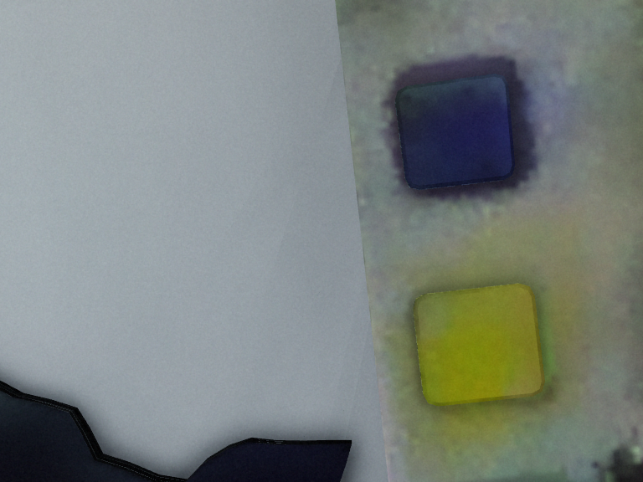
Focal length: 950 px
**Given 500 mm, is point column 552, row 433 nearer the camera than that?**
yes

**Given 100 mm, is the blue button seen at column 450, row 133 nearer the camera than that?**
no

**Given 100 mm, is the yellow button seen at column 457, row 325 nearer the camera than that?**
no

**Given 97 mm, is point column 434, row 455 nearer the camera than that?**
no

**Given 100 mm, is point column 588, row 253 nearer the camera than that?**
no

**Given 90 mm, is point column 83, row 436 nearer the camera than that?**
no

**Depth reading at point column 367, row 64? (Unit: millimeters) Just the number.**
216

